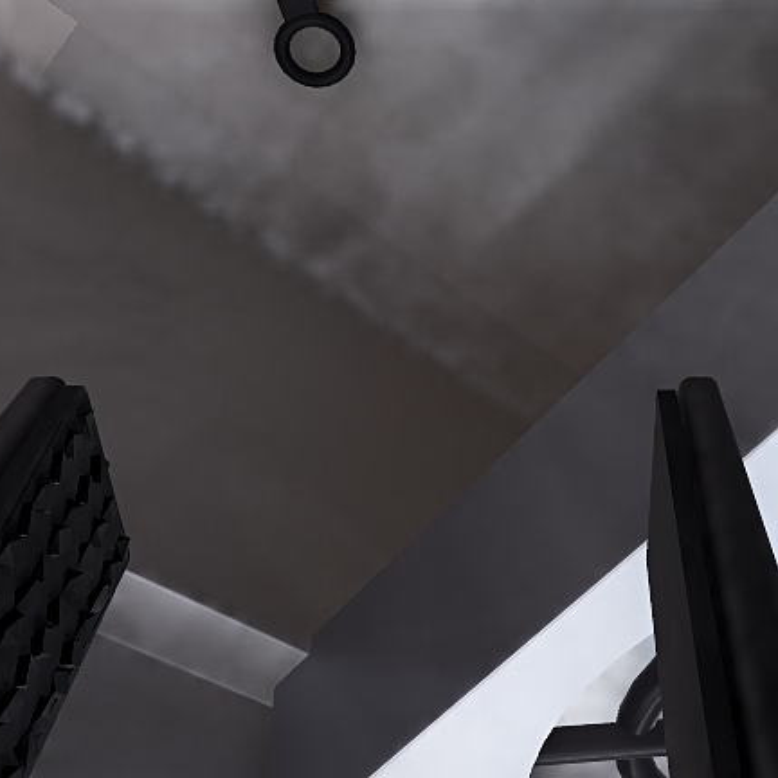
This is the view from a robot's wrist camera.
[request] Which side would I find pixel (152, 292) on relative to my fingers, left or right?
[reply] left
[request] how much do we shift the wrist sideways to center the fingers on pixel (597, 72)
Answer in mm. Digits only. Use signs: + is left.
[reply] -33
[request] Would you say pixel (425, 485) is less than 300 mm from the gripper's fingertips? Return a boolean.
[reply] true
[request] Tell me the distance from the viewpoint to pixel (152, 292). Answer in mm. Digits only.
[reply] 283
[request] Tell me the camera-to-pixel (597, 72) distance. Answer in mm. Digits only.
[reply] 326
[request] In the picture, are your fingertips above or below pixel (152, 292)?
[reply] below
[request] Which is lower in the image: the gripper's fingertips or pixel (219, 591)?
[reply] pixel (219, 591)
